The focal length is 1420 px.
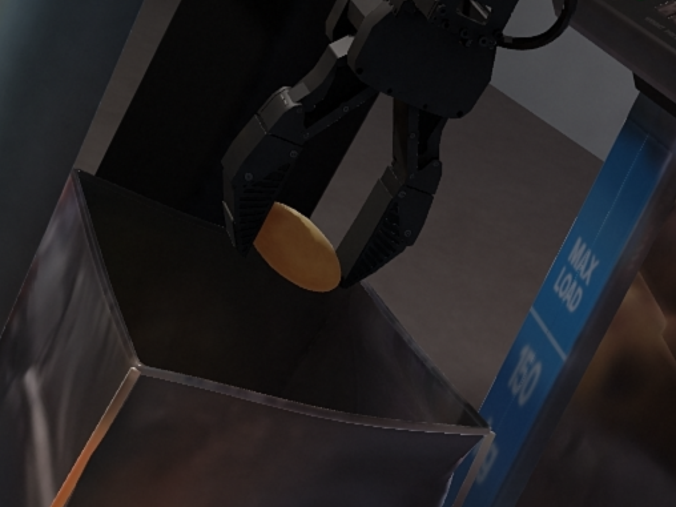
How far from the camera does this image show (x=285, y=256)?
0.827m

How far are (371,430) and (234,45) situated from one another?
0.663m

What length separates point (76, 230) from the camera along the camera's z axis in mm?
886

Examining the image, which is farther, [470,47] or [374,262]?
[374,262]

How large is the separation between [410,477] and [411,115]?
0.223 meters

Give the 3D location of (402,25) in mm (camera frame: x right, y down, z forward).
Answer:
(34, -121, 758)

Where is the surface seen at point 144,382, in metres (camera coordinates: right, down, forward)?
(-0.099, 0.066, 0.737)

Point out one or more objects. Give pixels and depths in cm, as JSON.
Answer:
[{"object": "potato", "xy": [273, 241], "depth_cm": 82.4}]

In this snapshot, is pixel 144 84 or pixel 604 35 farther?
pixel 144 84

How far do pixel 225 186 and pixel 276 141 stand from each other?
47mm

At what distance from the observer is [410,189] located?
32.78 inches

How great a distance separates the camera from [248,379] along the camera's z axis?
41.89 inches

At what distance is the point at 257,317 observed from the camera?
1.043m

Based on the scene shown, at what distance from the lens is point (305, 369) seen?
1.072m

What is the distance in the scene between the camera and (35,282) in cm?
90.7

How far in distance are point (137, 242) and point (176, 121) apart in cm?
47.6

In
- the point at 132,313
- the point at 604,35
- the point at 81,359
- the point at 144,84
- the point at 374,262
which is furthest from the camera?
the point at 144,84

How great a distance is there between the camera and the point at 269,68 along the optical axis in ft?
4.508
